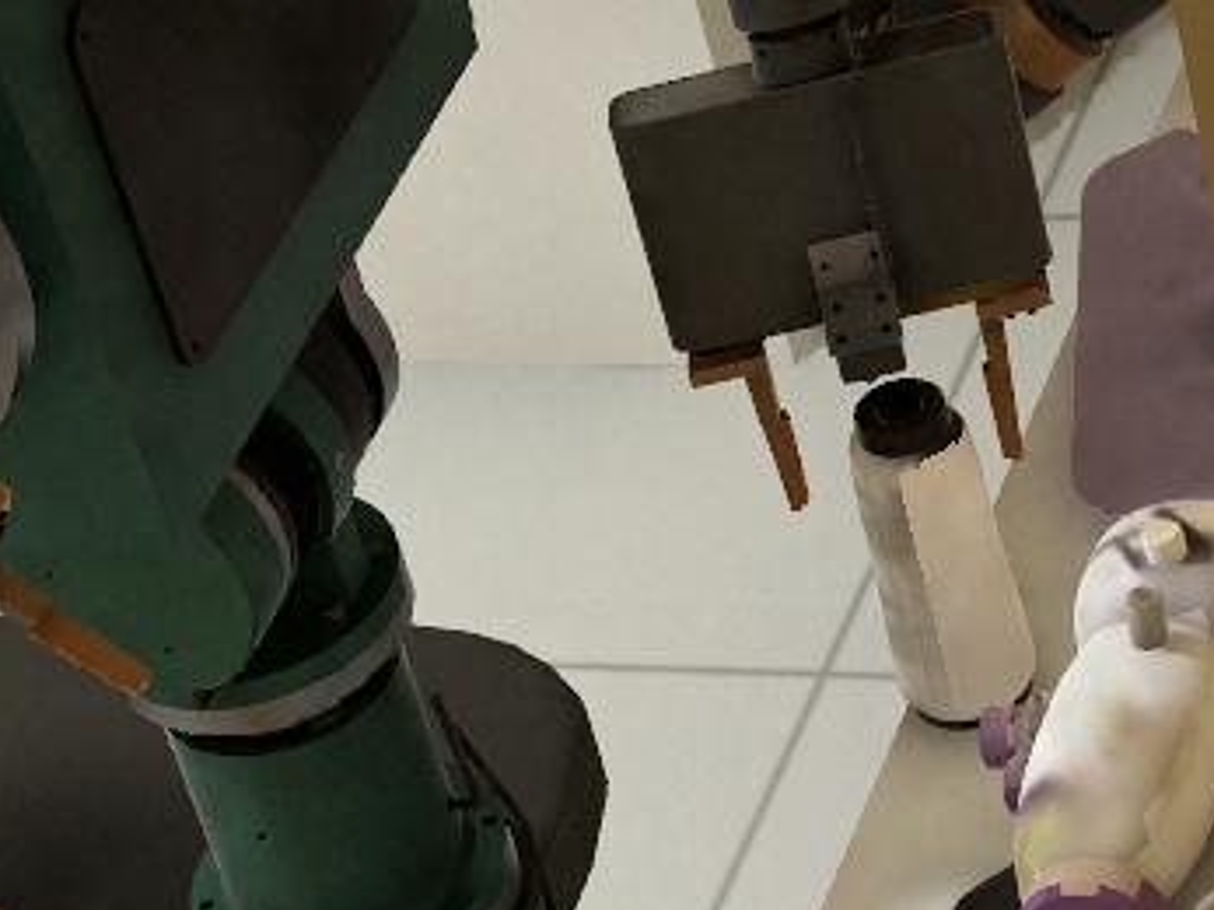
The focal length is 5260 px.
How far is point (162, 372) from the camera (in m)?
1.83
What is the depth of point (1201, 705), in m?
1.65
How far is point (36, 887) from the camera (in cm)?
265.5
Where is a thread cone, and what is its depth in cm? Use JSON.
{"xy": [911, 428], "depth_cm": 189.3}
